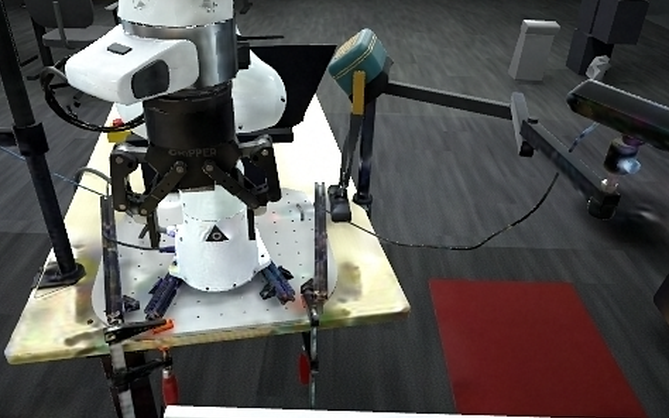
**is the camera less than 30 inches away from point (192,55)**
yep

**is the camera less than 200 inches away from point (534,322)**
yep

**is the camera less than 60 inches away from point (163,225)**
yep

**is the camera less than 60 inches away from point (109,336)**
yep

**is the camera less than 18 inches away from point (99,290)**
nope

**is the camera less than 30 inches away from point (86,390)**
nope

